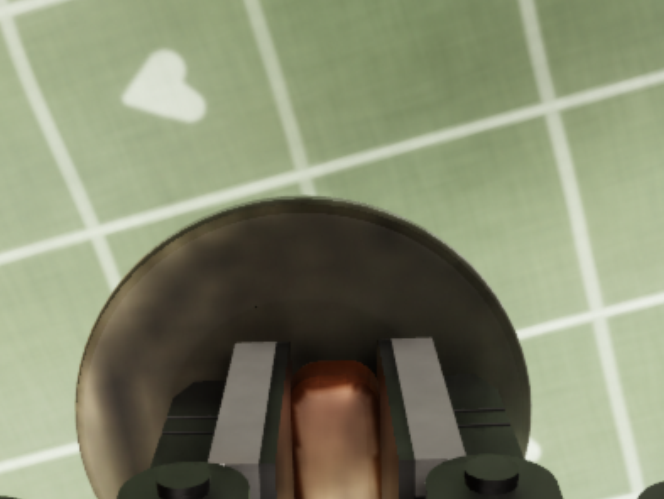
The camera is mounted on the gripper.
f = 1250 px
which nearer pixel (108, 144) or pixel (391, 300): pixel (391, 300)
sensor-to-pixel (206, 322) distance: 15.5 cm
range pixel (583, 394) to pixel (604, 110): 6.4 cm
